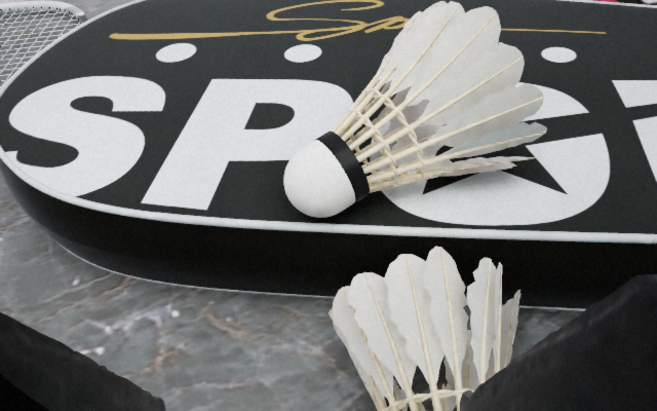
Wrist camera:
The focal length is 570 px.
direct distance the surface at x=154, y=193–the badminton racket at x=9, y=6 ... 39 cm.
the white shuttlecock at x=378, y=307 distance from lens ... 17 cm.
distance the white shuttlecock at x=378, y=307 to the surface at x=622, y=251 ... 9 cm.
